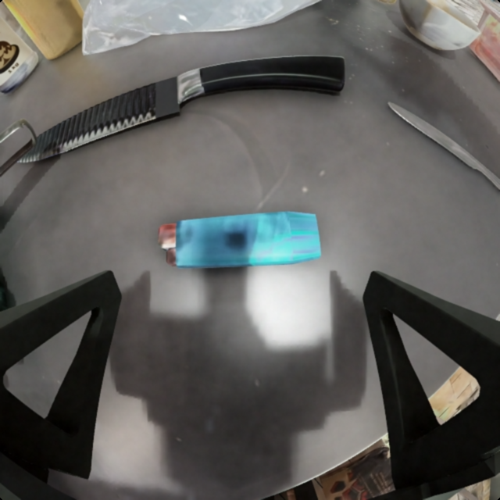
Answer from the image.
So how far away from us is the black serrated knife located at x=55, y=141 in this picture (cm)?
About 14.5 cm from the camera.
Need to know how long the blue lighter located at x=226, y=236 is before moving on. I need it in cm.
I'd guess 8.4 cm.
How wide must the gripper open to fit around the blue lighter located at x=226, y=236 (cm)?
About 2.7 cm.
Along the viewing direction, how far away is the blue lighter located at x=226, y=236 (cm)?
It's roughly 12.0 cm from the lens.
